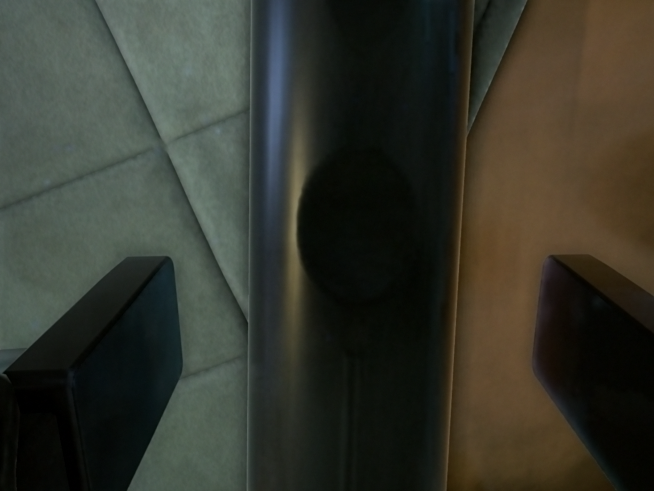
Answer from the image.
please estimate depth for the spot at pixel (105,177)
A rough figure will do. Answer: 11 cm.
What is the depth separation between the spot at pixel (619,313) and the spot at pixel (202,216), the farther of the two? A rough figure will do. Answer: 5 cm.
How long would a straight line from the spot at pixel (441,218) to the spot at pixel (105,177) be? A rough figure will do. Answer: 7 cm.
